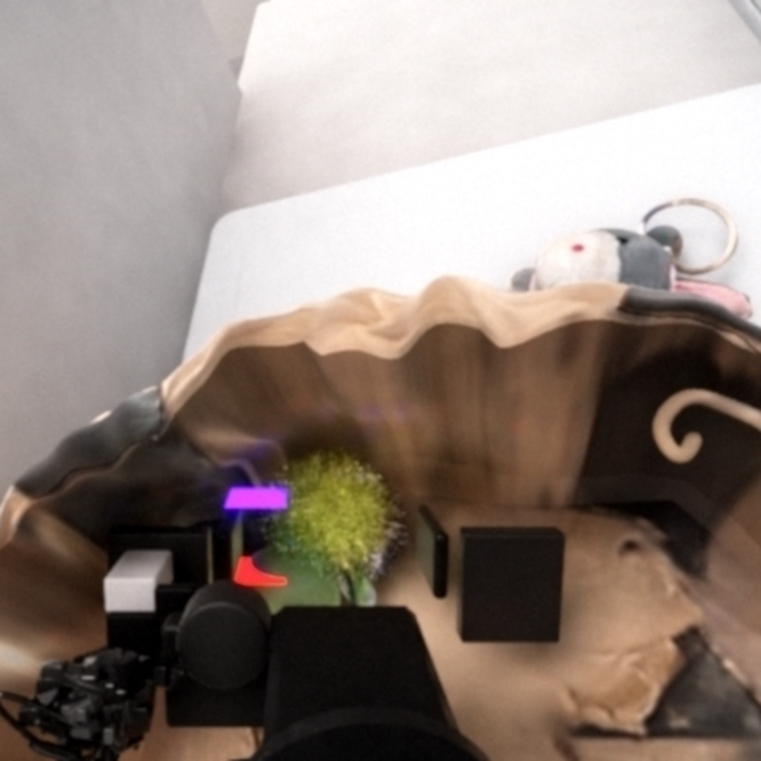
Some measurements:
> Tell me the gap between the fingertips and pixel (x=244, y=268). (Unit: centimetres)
18.5 centimeters.
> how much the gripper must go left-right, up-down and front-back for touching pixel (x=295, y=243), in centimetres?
Left: 1.3 centimeters, up: 11.1 centimeters, forward: 15.1 centimeters.
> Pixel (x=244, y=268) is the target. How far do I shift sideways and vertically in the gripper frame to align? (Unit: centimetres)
Left: 4.2 centimeters, up: 9.7 centimeters.
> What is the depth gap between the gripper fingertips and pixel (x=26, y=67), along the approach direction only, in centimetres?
5.8 centimeters.
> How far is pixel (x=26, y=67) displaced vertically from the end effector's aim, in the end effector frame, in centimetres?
Up: 16.7 centimeters.
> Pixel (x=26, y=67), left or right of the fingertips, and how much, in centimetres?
Left: 11.8 centimeters.
